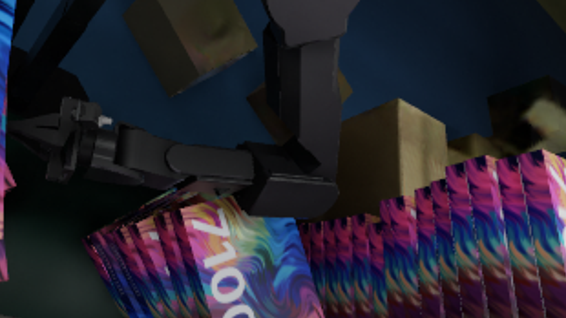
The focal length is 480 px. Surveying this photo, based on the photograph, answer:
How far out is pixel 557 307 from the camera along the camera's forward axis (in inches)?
30.86

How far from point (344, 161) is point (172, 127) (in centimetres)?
81.3

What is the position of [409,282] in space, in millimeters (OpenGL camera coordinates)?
(228, -233, -941)

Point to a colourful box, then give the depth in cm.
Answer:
(260, 300), 84.9 cm

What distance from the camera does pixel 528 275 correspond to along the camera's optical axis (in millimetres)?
824

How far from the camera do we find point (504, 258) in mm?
843

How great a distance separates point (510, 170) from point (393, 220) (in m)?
0.21

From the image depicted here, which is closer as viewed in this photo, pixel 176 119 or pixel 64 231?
pixel 64 231

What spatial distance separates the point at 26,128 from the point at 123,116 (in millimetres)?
1383

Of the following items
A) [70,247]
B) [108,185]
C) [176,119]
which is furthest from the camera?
[176,119]

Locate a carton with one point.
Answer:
[203,24]

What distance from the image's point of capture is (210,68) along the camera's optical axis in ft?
6.52

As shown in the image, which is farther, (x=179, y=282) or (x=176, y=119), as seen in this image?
(x=176, y=119)

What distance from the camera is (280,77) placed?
670 mm

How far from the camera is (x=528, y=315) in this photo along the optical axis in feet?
2.65

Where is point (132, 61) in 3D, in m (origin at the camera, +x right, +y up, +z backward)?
(-0.645, 0.413, -2.010)

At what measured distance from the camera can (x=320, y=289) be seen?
1087mm

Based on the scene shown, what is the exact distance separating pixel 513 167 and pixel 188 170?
548 millimetres

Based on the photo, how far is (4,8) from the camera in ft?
1.74
